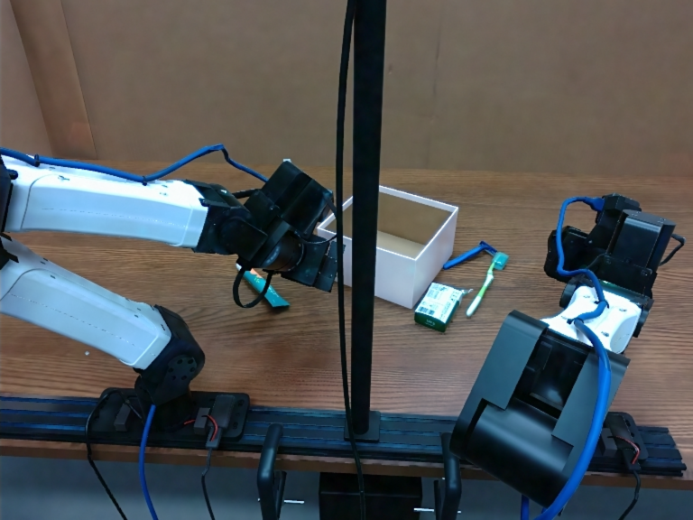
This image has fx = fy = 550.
What is the distance between the camera and the point at (441, 196)? Measure in inches. Reply in plain English.

Close to 48.6 in.

What is the distance between the camera and the point at (313, 255)? Measure in inches. Reply in plain English.

Close to 29.2 in.

What is the distance between the camera and the point at (562, 92)? Measure in inches. Reply in plain English.

Close to 48.0 in.

